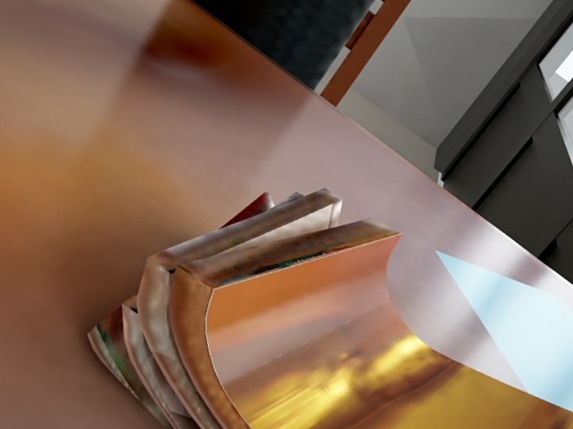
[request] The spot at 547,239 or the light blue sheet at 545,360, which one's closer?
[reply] the light blue sheet at 545,360
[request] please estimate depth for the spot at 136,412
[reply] 9.0 in
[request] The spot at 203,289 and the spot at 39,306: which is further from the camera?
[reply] the spot at 39,306
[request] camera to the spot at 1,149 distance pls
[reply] 11.6 in
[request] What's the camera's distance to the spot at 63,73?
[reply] 14.6 in
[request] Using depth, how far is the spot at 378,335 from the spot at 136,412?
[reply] 3.6 in
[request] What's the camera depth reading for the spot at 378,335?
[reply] 11.2 in
